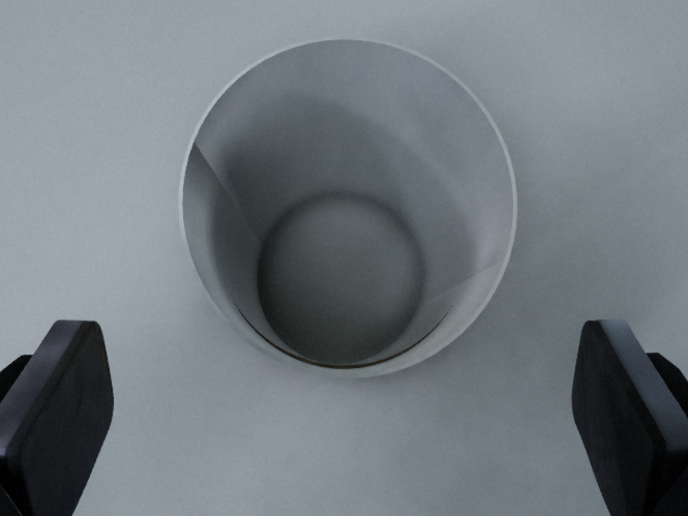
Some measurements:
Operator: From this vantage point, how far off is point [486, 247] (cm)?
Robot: 18.8
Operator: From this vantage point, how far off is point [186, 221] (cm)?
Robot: 17.7
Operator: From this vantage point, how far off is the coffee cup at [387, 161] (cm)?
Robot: 23.2
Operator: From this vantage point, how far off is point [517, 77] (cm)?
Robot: 27.1
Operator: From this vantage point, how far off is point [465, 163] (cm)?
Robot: 19.7
